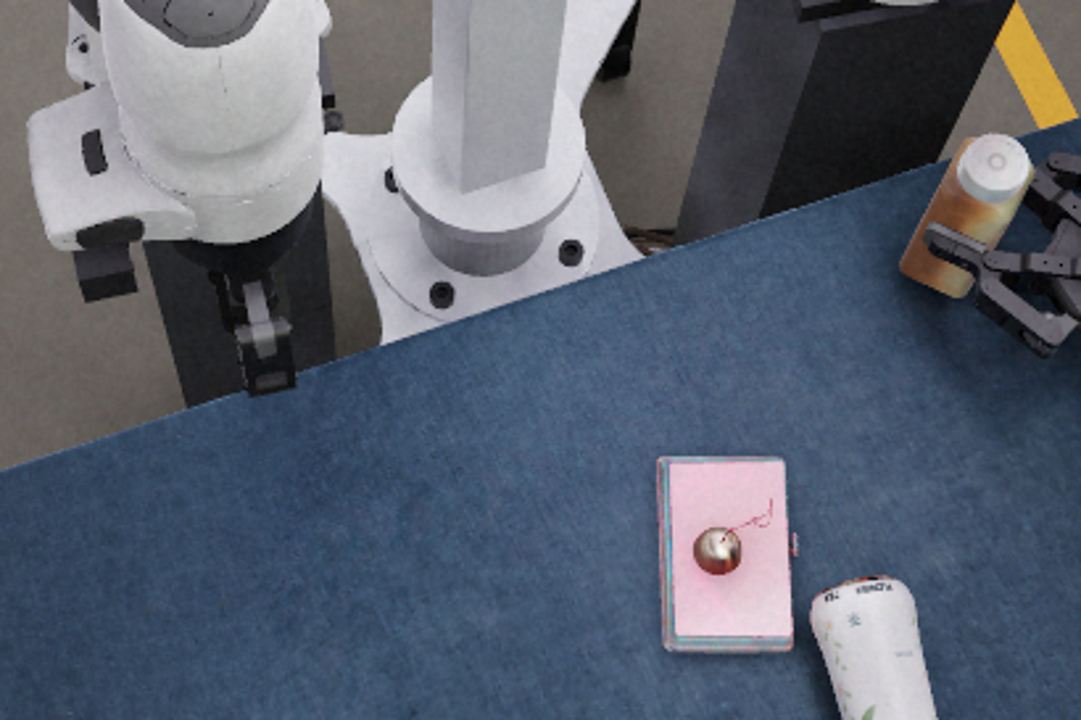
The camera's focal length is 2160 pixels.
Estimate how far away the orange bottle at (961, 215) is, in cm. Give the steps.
Real size ≈ 4.7 cm
Edges: (930, 199), (1001, 235)
Apparent size = √((1001 - 930)² + (235 - 199)²) = 80 px
Depth = focal length · real size / apparent size = 2160 · 4.7 / 80 = 126.9 cm
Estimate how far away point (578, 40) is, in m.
2.111
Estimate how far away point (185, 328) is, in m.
1.797
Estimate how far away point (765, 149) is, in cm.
172.7
